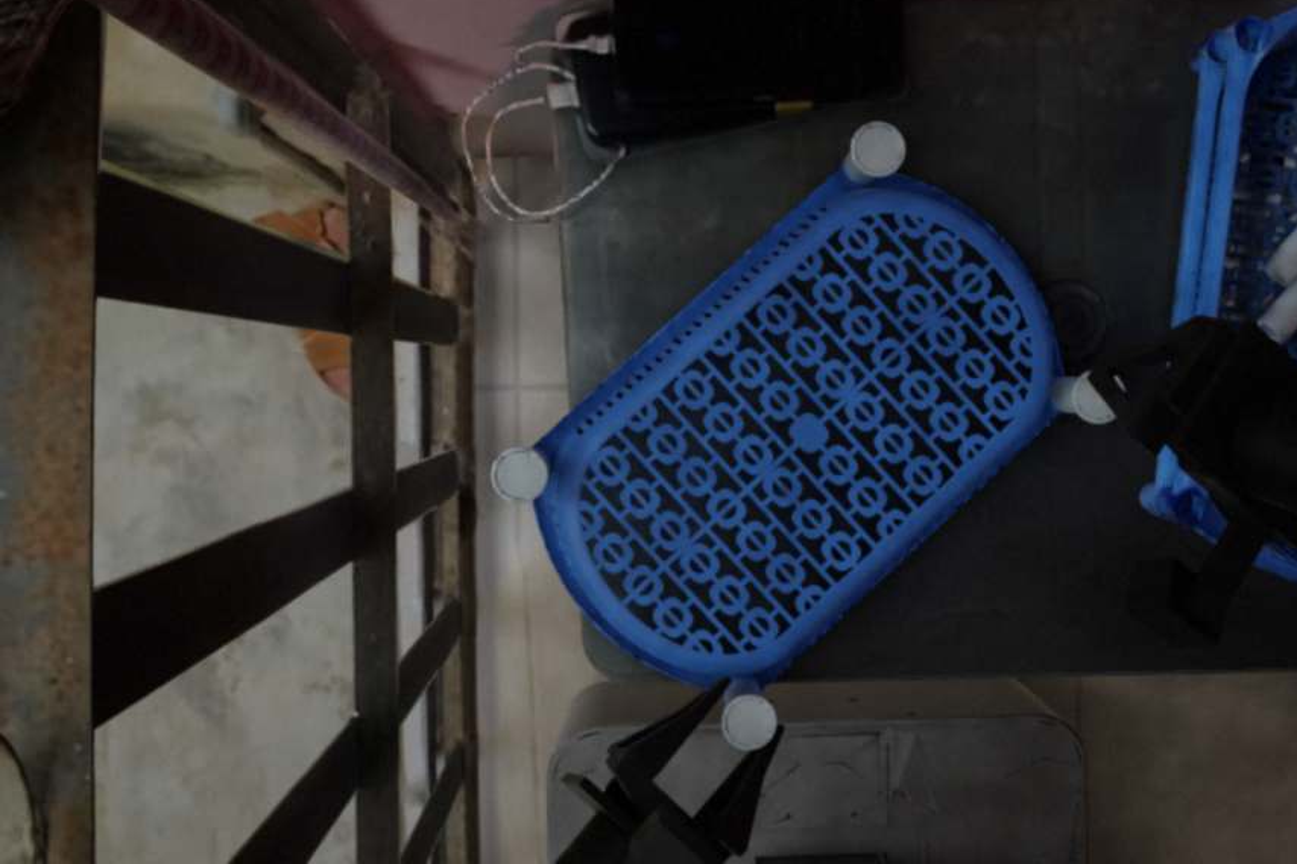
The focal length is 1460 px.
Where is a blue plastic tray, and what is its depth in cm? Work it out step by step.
Location: (842, 196)
Edges: (589, 620), (1004, 240)
Apparent span = √((1004 - 589)² + (620 - 240)²) = 563 px
Real span ≈ 32.5 cm
Distance from the camera = focal length × real span / apparent span = 1460 × 32.5 / 563 = 84.3 cm
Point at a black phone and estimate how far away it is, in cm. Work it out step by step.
Location: (787, 63)
Edges: (612, 45), (905, 33)
Apparent span = √((905 - 612)² + (45 - 33)²) = 293 px
Real span ≈ 17.5 cm
Distance from the camera = focal length × real span / apparent span = 1460 × 17.5 / 293 = 87.2 cm
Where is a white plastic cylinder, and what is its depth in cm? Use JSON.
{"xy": [738, 723], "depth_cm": 81.0}
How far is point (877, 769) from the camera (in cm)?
134.3
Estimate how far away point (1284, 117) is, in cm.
88.0
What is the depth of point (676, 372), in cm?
83.2
